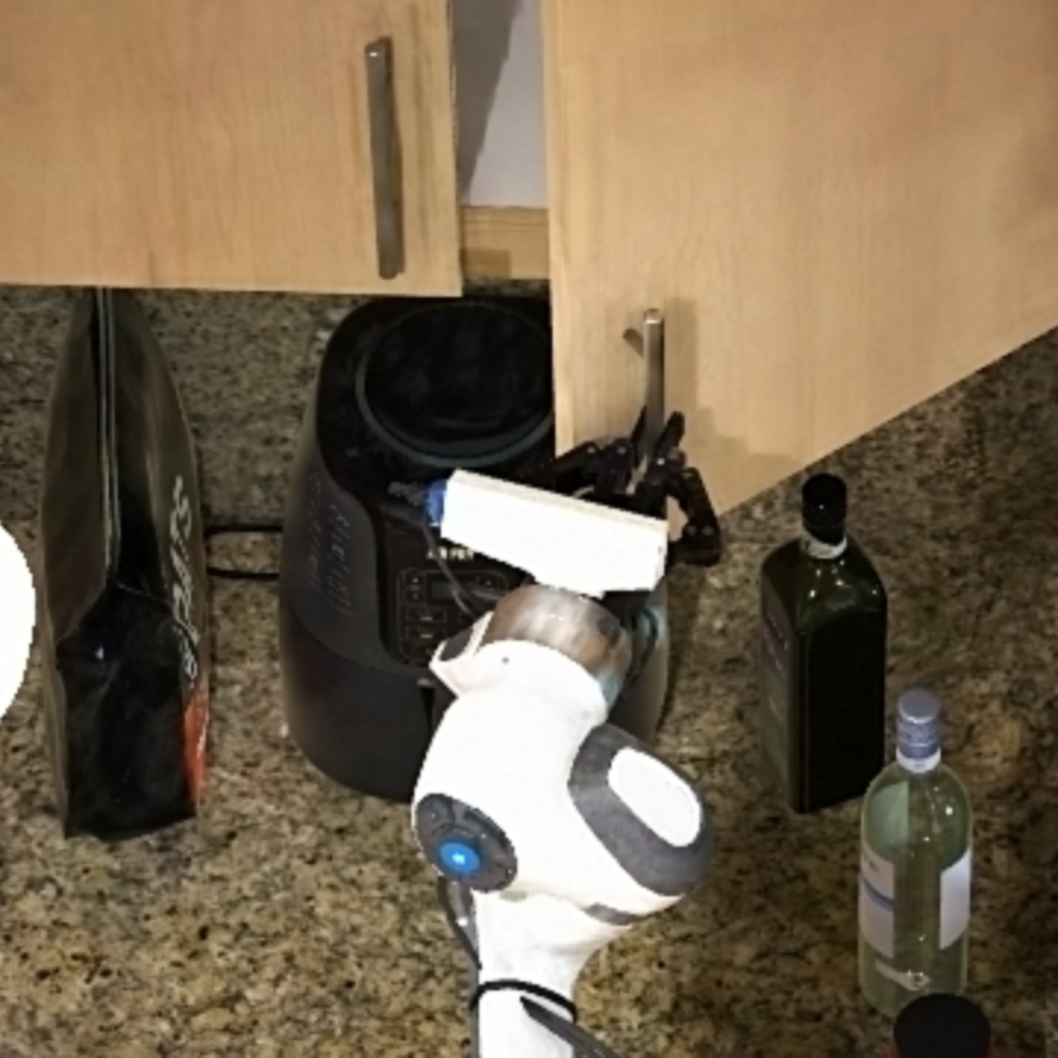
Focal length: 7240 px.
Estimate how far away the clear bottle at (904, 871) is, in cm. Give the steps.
True span ≈ 7.3 cm
Endpoints: (861, 870), (969, 873)
Apparent span = √((969 − 861)² + (873 − 870)²) = 108 px
Depth = focal length × true span ÷ apparent span = 7240 × 7.3 ÷ 108 = 489.4 cm
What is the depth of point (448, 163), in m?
4.597
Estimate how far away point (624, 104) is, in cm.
422.8
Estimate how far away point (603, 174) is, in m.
4.260
